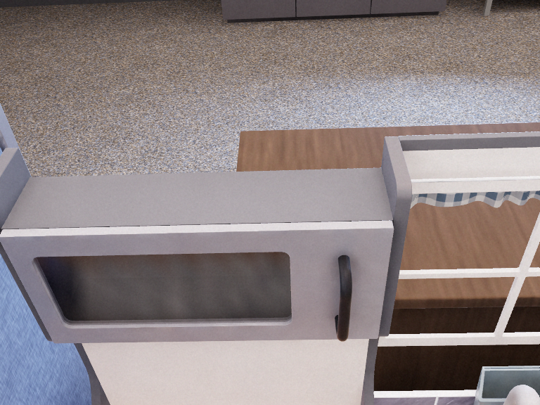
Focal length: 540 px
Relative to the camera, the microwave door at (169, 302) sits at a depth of 50.1 centimetres.
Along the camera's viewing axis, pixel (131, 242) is 44.5 centimetres out.
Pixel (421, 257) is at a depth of 86.7 centimetres.
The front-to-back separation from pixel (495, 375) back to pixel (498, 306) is 11.7 centimetres.
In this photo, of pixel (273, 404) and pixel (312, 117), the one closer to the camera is pixel (273, 404).
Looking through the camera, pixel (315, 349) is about 61.5 centimetres away.
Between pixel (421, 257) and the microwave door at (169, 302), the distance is 49.6 centimetres.
